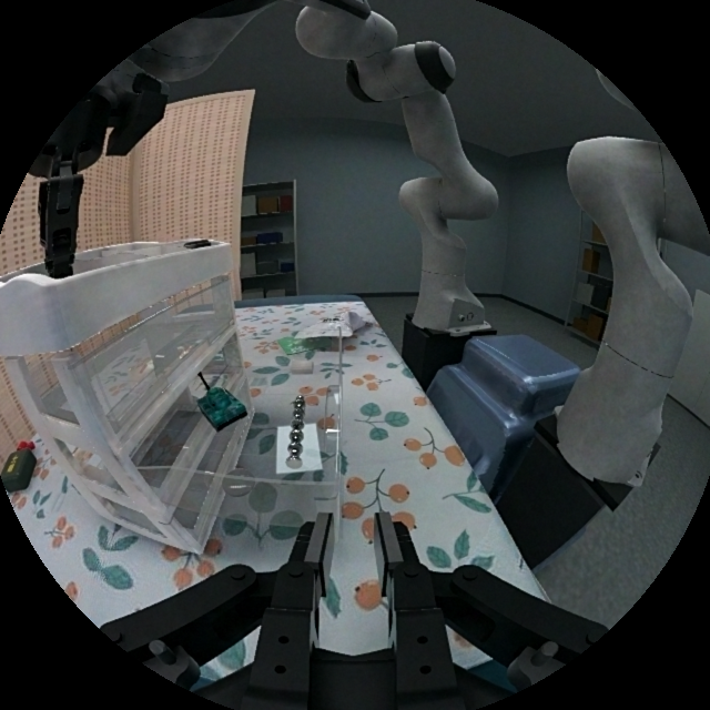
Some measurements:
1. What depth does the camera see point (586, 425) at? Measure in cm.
20.6 cm
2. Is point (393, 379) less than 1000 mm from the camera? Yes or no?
yes
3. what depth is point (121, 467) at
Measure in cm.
9.4 cm
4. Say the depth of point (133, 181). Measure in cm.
63.2 cm
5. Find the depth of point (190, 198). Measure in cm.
77.2 cm
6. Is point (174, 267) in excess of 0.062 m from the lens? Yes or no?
yes
